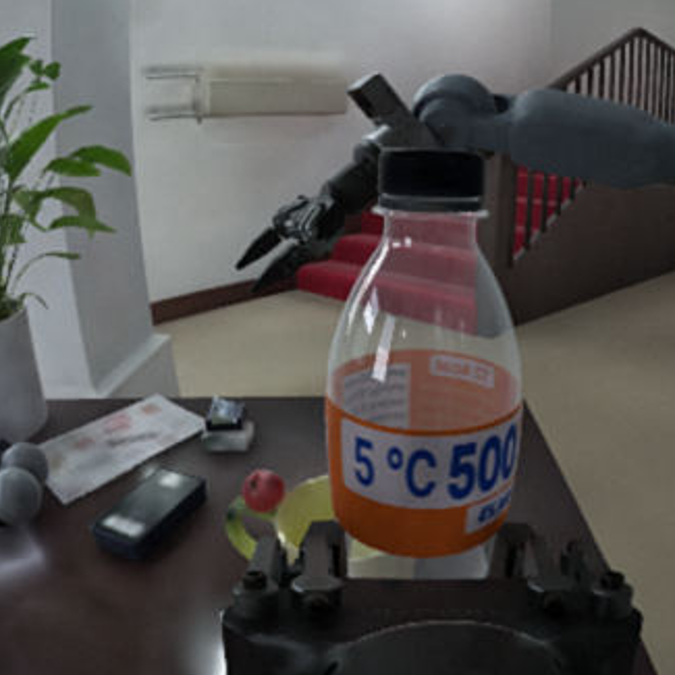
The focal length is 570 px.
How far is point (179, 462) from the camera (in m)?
0.583
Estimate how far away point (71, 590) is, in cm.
39.9
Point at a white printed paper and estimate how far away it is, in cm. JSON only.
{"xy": [88, 445], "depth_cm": 60.2}
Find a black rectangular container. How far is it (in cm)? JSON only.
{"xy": [133, 528], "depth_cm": 44.4}
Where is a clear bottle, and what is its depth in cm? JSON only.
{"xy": [416, 507], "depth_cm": 16.6}
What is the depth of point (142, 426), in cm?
64.6
